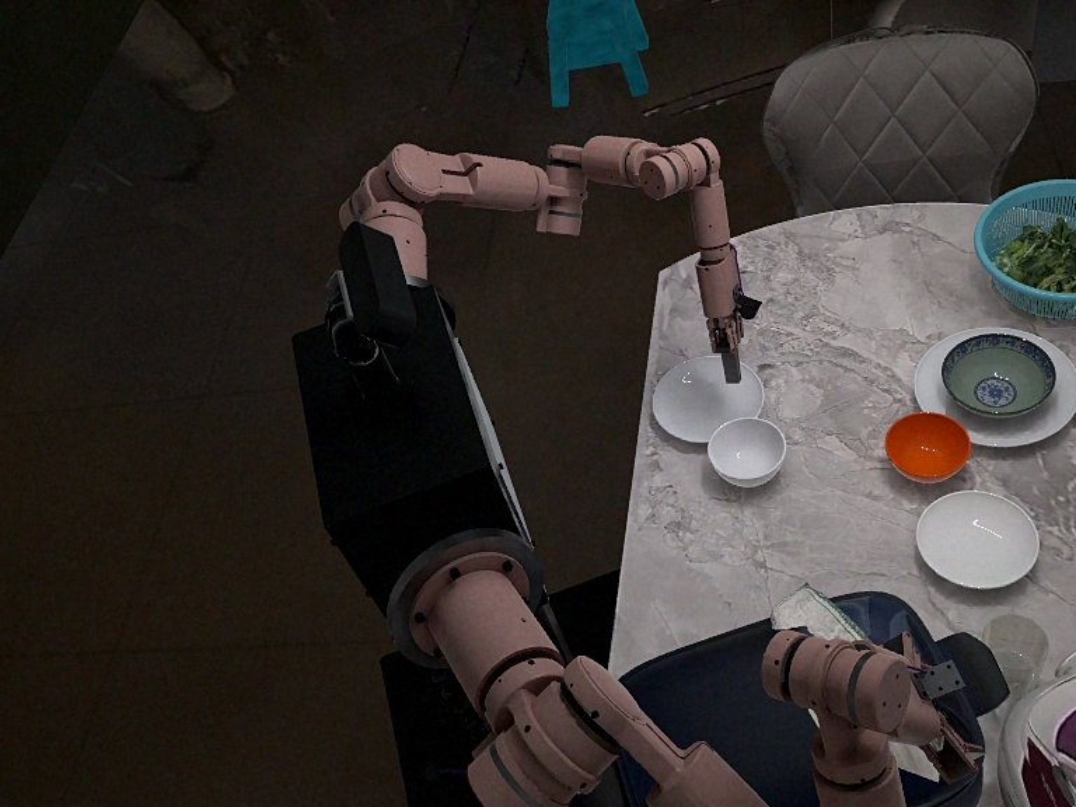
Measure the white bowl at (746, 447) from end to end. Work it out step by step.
True size ~ 11.3 cm
Opposite edges: (707, 452), (785, 452)
Size in the image = 785 - 707 = 78 px
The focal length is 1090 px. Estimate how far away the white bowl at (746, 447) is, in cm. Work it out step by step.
Depth = focal length * true size / size in the image = 1090 * 11.3 / 78 = 157.9 cm
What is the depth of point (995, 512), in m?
1.492
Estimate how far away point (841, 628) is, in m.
1.256
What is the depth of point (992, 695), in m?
1.216
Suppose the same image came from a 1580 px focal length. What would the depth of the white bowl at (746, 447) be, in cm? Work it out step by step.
Depth = focal length * true size / size in the image = 1580 * 11.3 / 78 = 228.9 cm
